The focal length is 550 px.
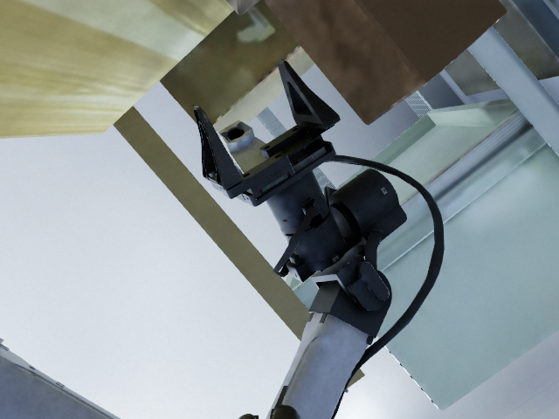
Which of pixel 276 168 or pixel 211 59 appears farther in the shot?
pixel 211 59

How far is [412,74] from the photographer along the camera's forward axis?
402 millimetres

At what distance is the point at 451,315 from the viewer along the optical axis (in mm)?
773

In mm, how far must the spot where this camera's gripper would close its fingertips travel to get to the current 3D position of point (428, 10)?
380

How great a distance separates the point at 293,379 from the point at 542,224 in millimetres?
421

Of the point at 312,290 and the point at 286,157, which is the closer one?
the point at 286,157

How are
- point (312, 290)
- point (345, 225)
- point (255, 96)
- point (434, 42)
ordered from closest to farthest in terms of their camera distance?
1. point (434, 42)
2. point (345, 225)
3. point (312, 290)
4. point (255, 96)

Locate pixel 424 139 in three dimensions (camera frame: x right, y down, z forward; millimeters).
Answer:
(400, -194, 1509)

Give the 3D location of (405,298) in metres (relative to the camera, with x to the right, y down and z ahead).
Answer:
(0.179, 0.127, 0.776)

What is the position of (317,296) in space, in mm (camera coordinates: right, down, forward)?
(42, 96, 605)

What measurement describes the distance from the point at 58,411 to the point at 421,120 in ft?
4.348

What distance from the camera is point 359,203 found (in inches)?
22.73

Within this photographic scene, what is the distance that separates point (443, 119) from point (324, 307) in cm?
96.1

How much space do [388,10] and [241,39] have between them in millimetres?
442

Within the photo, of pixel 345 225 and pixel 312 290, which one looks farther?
pixel 312 290

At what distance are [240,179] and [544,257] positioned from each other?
47.7cm

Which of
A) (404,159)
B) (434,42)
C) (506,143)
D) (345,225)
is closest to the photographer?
(434,42)

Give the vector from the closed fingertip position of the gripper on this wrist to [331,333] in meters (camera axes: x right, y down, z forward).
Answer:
(0.054, 0.083, 0.447)

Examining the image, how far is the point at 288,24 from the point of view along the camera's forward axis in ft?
1.603

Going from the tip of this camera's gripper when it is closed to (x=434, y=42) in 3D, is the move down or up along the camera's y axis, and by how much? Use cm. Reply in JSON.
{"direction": "up", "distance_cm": 16.4}

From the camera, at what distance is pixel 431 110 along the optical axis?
1568mm

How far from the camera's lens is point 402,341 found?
2.583 feet

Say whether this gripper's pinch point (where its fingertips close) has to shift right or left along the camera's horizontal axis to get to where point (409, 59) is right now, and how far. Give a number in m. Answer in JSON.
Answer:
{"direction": "right", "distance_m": 0.097}

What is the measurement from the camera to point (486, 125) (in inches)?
39.61

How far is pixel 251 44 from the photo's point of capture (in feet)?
2.649

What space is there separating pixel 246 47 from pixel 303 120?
0.975 ft

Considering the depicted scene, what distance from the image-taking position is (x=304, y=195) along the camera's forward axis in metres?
0.538
